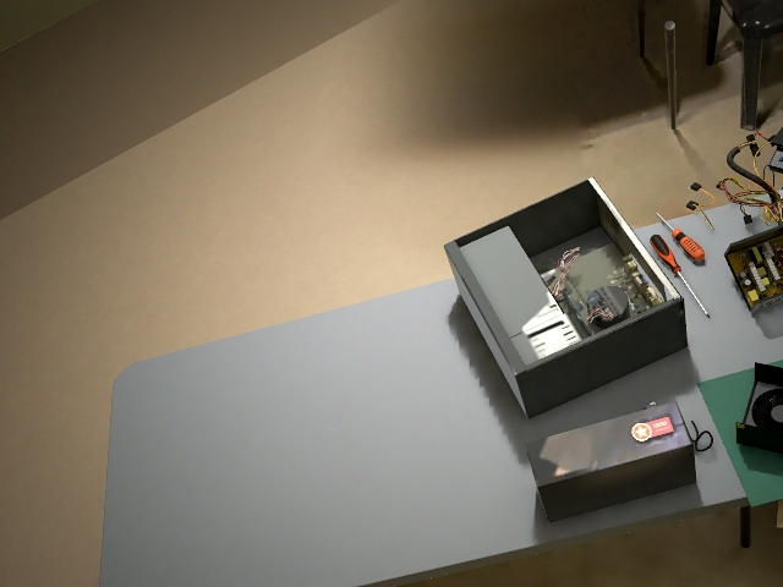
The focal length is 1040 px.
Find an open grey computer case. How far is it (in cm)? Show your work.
Position in the image: (547, 278)
Opposite edges: (530, 205), (611, 382)
Size in the image = sqrt((611 - 530)**2 + (382 - 205)**2) = 195 px
True size ~ 44.9 cm
Distance from the camera = focal length * true size / size in the image = 1040 * 44.9 / 195 = 239.5 cm
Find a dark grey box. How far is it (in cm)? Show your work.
Position in the image: (598, 482)
Opposite edges: (535, 484), (692, 440)
Size in the image = sqrt((692 - 535)**2 + (484 - 440)**2) = 163 px
True size ~ 30.0 cm
Distance from the camera = focal length * true size / size in the image = 1040 * 30.0 / 163 = 191.4 cm
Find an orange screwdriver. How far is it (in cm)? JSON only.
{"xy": [688, 242], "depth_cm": 236.8}
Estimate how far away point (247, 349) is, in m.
2.559
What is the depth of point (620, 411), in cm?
218.4
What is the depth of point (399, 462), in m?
2.249
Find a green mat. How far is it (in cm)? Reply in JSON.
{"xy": [746, 462], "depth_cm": 204.0}
